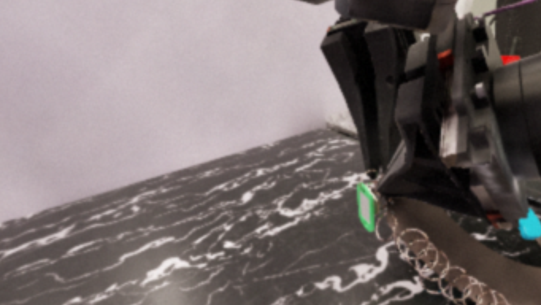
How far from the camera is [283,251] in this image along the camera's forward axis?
0.317 metres

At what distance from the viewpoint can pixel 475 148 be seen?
95mm

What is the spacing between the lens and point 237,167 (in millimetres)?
551

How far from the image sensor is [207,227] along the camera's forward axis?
39.4 centimetres

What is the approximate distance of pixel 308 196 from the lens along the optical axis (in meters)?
0.411

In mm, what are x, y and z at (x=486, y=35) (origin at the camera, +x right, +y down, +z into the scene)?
(99, -53, 119)

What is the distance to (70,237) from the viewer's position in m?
0.444

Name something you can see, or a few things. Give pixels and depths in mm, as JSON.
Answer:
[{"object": "ring-edged oval disc", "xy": [479, 272], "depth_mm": 180}]

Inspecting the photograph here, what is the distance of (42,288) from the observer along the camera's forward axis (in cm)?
36.0

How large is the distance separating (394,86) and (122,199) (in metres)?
0.436

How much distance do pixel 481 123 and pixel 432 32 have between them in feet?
0.128

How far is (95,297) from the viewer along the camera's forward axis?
325 millimetres

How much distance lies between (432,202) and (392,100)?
0.089 m

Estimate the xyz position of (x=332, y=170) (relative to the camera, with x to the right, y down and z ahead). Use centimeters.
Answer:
(10.8, 3.0, 46.8)

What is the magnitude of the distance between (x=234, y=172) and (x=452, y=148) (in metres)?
0.455

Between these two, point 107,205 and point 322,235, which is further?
point 107,205
